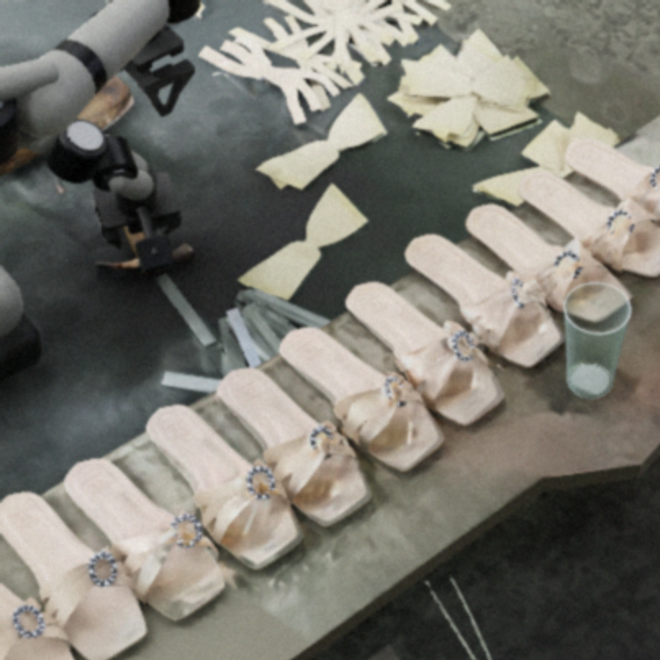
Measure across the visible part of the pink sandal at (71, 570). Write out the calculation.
True size ≈ 8.7 cm
Edges: (39, 589), (109, 549)
Size in the image = √((109 - 39)² + (589 - 549)²) = 81 px
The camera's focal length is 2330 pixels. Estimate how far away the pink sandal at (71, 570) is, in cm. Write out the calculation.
Depth = focal length · true size / size in the image = 2330 · 8.7 / 81 = 250.3 cm
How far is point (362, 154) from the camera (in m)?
3.293
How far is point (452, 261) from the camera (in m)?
2.919
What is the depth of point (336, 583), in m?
2.619
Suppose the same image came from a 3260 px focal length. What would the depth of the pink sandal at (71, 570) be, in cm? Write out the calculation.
Depth = focal length · true size / size in the image = 3260 · 8.7 / 81 = 350.1 cm
